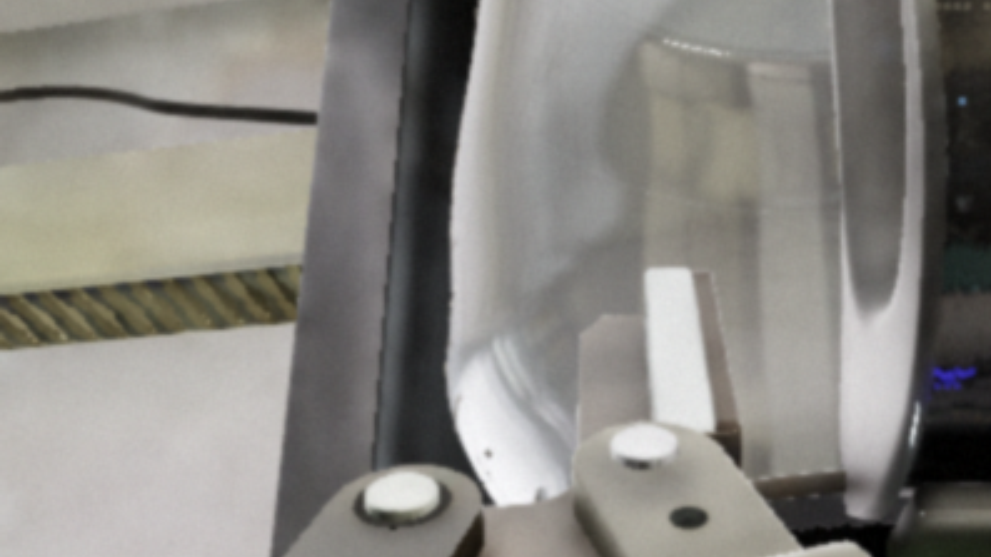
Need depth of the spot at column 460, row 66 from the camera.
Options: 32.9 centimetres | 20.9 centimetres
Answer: 32.9 centimetres
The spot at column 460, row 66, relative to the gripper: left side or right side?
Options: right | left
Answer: left
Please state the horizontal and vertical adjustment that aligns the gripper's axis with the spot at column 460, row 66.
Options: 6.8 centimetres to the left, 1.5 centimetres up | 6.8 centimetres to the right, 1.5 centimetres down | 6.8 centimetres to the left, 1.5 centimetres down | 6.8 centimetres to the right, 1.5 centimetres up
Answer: 6.8 centimetres to the left, 1.5 centimetres down
